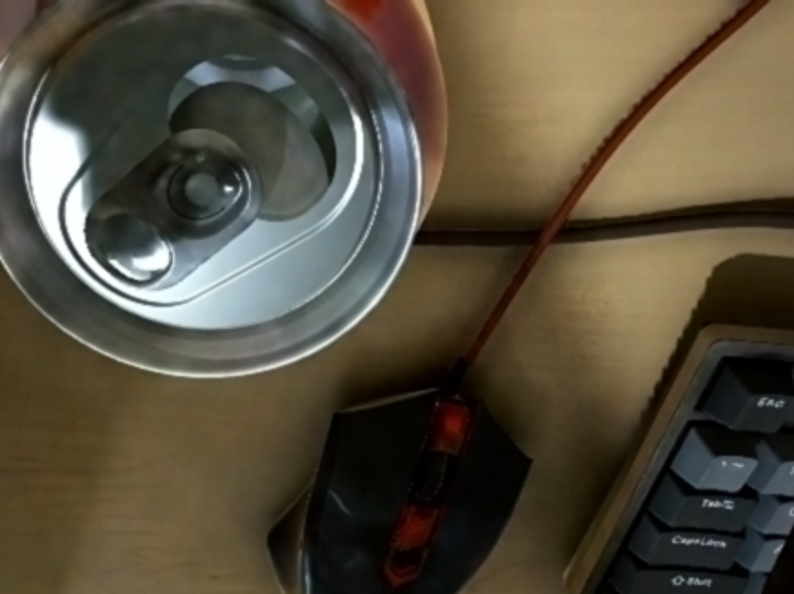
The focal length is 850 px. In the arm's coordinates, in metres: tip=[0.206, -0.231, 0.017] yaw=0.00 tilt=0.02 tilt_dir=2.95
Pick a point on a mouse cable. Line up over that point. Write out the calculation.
Mouse cable: pixel (649, 99)
Going straight down, the gripper lands at: (329, 320)
Error right in the picture ≈ 0.085 m
Error up in the picture ≈ -0.010 m, after correcting for the viewing angle (in raw pixels, the point is above the landing spot)
Picture right, in the arm's axes = (cos(yaw), sin(yaw)) = (cos(0.00), sin(0.00)) = (1.000, 0.000)
Picture up, in the arm's axes = (-sin(yaw), cos(yaw)) = (0.000, 1.000)
Move = error right × picture right + error up × picture up = 0.085 × (1.000, 0.000) + (-0.010) × (0.000, 1.000) = (0.085, -0.010) m
New position = tip + move = (0.206, -0.231) + (0.085, -0.010) = (0.291, -0.241) m
Distance to move = √(0.085² + (-0.010)²) = 0.086 m
Lined up to begin with (within 0.02 m)? 0.086 ≥ 0.02, so no
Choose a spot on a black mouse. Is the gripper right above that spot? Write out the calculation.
Black mouse: pixel (446, 507)
Going straight down, the gripper lands at: (329, 320)
Error right in the picture ≈ 0.044 m
Error up in the picture ≈ -0.131 m
Picture right, in the arm's axes = (cos(yaw), sin(yaw)) = (cos(0.00), sin(0.00)) = (1.000, 0.000)
Picture up, in the arm's axes = (-sin(yaw), cos(yaw)) = (0.000, 1.000)
Move = error right × picture right + error up × picture up = 0.044 × (1.000, 0.000) + (-0.131) × (0.000, 1.000) = (0.044, -0.131) m
New position = tip + move = (0.206, -0.231) + (0.044, -0.131) = (0.250, -0.362) m
Distance to move = √(0.044² + (-0.131)²) = 0.138 m
Lined up (within 0.02 m)? 0.138 ≥ 0.02, so no
